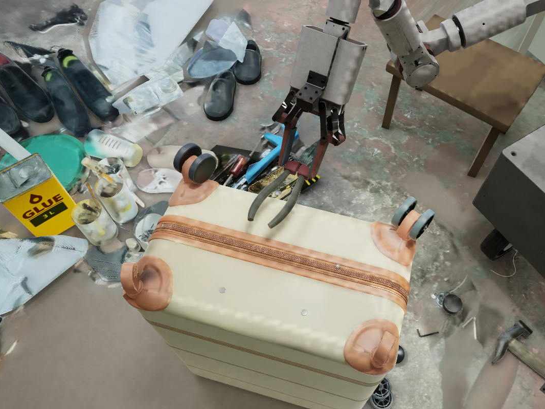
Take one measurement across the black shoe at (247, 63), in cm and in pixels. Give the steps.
Actual size ≈ 15.4 cm
Edges: (247, 40), (247, 84)
Apparent size = 84 - 40 = 44 px
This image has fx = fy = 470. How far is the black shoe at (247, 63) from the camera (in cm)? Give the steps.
Depth = focal length * actual size / apparent size = 470 * 15.4 / 44 = 164.5 cm
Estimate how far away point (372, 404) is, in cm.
104.4
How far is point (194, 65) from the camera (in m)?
1.474
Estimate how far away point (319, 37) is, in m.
0.611
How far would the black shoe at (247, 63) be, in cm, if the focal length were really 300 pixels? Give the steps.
Depth = focal length * actual size / apparent size = 300 * 15.4 / 44 = 105.0 cm
